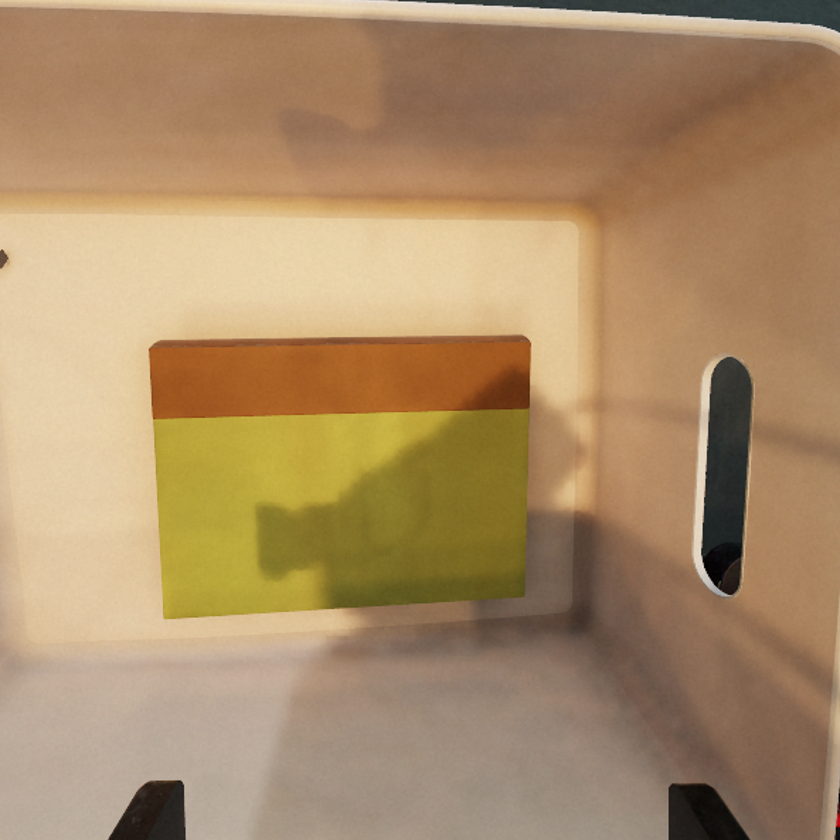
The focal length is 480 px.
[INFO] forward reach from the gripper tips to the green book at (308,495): 16 centimeters
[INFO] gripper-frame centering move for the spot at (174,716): left: 12 centimeters, then down: 11 centimeters
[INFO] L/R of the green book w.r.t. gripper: left
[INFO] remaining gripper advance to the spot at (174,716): 15 centimeters
